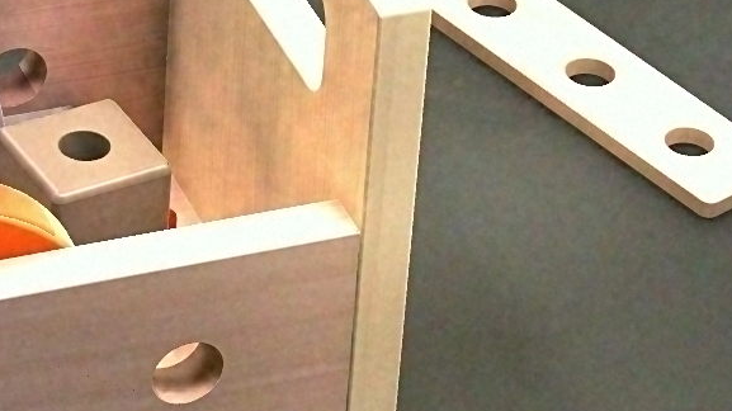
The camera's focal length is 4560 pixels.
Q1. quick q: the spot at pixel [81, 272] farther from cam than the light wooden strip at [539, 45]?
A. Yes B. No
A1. B. No

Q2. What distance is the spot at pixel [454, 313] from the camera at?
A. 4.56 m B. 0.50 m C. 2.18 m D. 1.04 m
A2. D. 1.04 m

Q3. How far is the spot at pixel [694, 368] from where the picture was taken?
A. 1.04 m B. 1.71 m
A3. A. 1.04 m

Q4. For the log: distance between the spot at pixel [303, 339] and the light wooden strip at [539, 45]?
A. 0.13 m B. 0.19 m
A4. B. 0.19 m

